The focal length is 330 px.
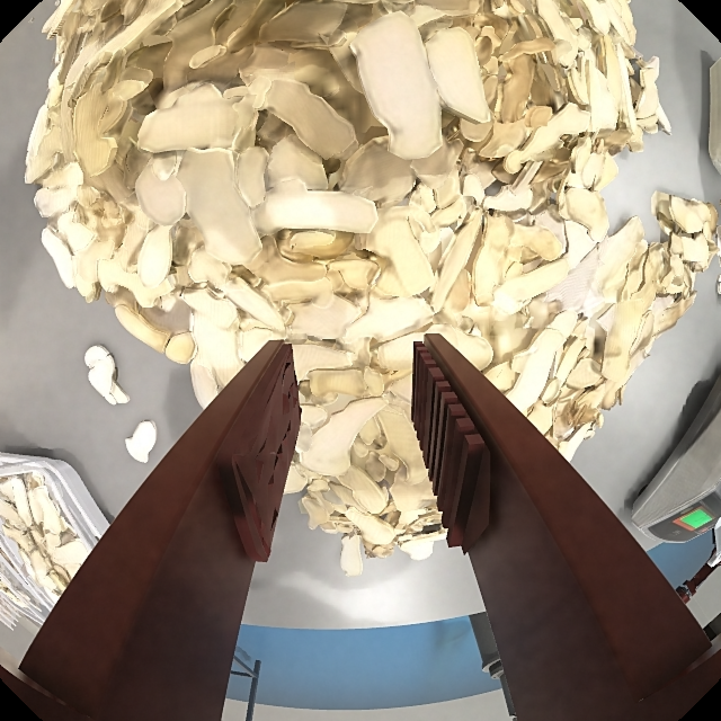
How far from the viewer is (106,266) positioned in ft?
0.473

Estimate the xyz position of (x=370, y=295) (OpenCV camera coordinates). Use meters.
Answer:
(0.004, -0.030, 0.153)

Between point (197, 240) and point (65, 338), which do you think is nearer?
point (197, 240)

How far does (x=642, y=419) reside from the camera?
0.646 ft

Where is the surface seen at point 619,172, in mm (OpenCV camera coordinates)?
(157, -114, 135)

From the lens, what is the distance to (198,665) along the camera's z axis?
0.020m

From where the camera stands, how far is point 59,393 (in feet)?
0.587

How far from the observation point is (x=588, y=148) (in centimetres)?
10.1

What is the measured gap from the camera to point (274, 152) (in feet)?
0.313

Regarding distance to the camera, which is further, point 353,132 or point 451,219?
point 451,219

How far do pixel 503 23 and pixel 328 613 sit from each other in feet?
1.465

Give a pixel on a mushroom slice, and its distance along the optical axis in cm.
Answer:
(152, 249), 11.7 cm

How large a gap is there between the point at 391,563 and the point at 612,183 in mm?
318

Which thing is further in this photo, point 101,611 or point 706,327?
point 706,327

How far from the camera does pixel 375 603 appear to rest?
0.263 metres

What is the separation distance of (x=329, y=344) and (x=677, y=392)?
0.953ft

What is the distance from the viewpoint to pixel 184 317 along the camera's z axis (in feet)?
0.527

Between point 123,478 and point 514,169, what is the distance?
32.0 cm
